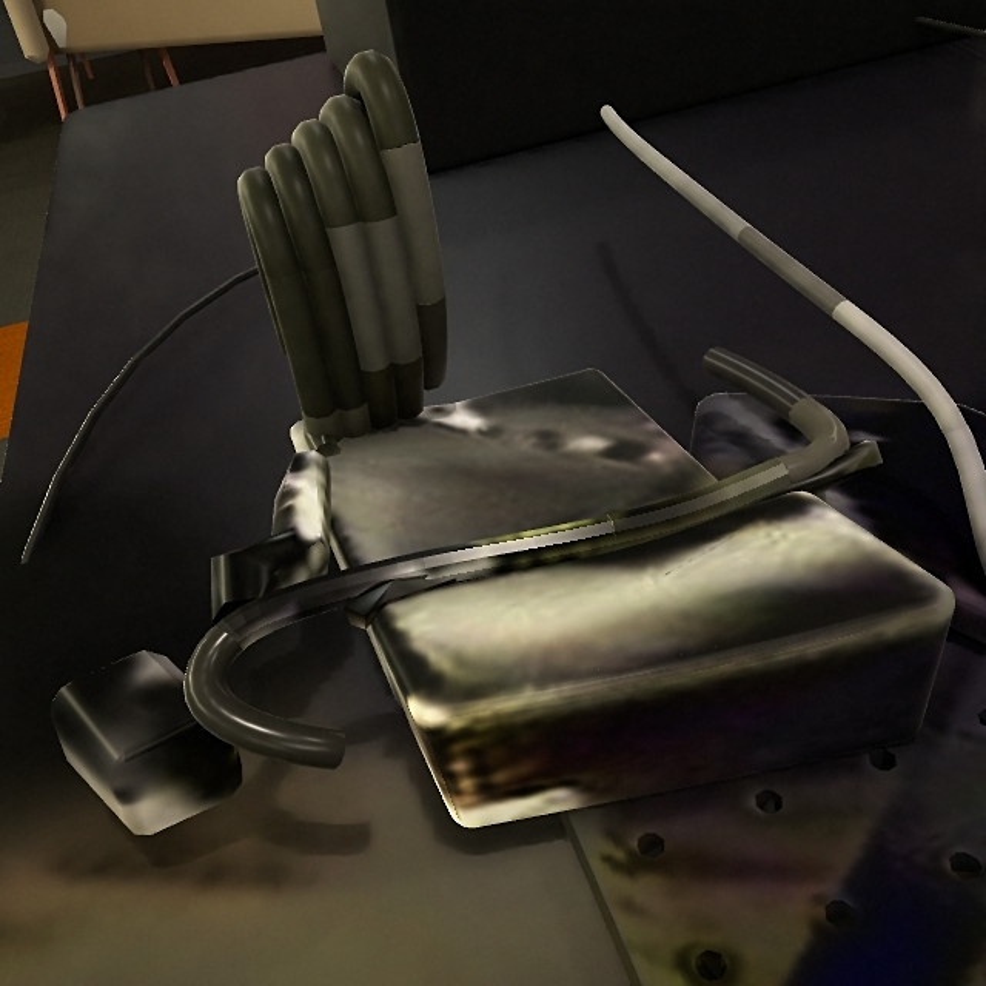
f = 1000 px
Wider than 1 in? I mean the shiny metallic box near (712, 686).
yes
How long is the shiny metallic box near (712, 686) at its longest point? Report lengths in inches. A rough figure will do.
4 in
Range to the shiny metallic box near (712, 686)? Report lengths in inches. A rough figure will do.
7 in
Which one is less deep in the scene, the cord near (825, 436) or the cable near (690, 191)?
the cord
